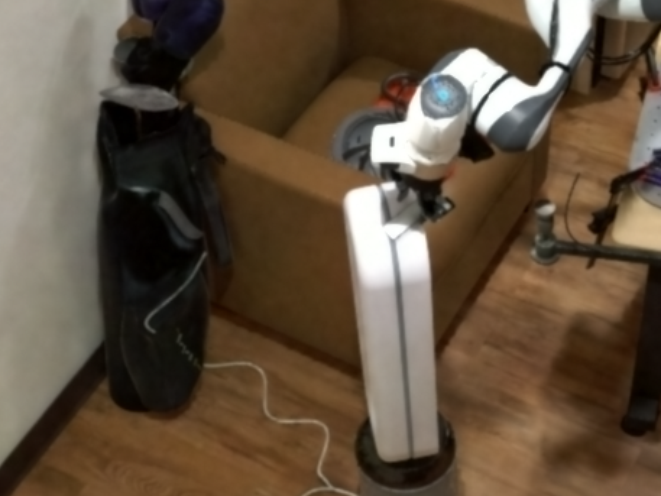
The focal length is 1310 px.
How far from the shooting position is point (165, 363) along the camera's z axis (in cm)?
304.5

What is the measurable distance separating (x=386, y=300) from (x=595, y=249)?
389 millimetres

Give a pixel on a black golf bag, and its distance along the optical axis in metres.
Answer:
[139, 301], 2.994 metres

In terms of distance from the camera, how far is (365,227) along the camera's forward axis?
218.9 cm

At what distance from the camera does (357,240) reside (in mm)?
2191

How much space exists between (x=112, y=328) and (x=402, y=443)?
85.5 centimetres

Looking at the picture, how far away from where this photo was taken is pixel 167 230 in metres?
2.913

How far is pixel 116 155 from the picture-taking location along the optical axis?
273.9 centimetres

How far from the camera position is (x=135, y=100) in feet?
8.844

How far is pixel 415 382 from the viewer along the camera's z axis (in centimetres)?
244.3

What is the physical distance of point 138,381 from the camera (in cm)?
312.5

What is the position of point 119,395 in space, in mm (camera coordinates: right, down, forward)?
(-515, 360, 3232)

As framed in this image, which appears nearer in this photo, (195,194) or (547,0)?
(547,0)

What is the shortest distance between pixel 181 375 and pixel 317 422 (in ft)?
1.135

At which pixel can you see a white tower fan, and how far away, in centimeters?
[402,356], 237.7 centimeters

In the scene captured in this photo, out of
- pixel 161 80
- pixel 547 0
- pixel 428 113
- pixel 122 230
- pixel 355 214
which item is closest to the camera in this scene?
pixel 428 113

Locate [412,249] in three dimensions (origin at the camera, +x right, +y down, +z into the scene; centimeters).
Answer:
(13.7, 0.2, 218.7)

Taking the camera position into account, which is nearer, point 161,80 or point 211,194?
point 161,80

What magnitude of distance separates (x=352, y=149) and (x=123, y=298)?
2.024 feet
